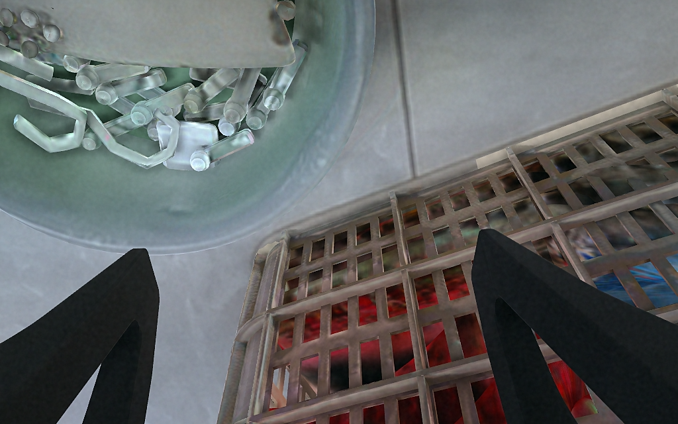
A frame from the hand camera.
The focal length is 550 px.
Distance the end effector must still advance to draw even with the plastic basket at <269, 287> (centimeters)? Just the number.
21.2
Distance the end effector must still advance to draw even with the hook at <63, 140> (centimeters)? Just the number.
25.3
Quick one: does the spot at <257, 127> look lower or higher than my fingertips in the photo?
higher
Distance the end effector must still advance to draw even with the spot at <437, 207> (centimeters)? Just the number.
24.0
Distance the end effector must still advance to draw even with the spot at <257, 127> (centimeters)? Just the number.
24.7
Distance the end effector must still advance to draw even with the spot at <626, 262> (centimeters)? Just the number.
11.8
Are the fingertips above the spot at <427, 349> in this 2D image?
yes
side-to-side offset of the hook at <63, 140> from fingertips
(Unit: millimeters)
left by 164
